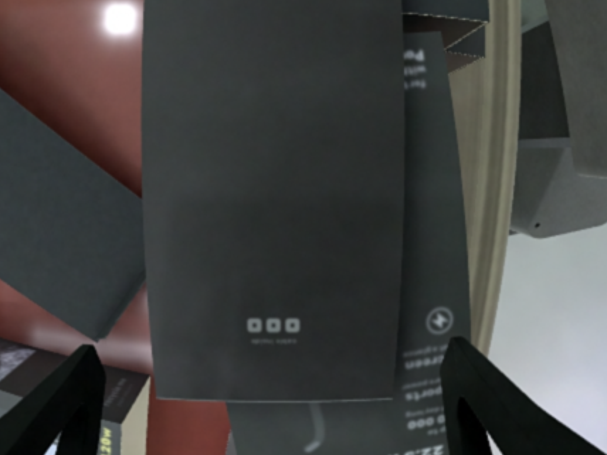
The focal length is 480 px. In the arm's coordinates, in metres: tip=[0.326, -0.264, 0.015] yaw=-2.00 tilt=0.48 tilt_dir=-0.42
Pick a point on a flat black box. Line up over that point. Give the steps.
Flat black box: at (229, 184)
Going straight down, the gripper lands at: (273, 307)
Gap right in the picture ≈ -0.014 m
Gap up in the picture ≈ 0.041 m
Picture right, in the arm's axes = (cos(yaw), sin(yaw)) = (cos(-2.00), sin(-2.00)) = (-0.416, -0.909)
Picture up, in the arm's axes = (-sin(yaw), cos(yaw)) = (0.909, -0.416)
Move = gap right × picture right + gap up × picture up = -0.014 × (-0.416, -0.909) + 0.041 × (0.909, -0.416) = (0.043, -0.004) m
Target = tip + move = (0.326, -0.264) + (0.043, -0.004) = (0.369, -0.268) m
Length of the move = √(0.043² + (-0.004)²) = 0.043 m
Lined up to begin with (within 0.02 m)? 0.043 ≥ 0.02, so no
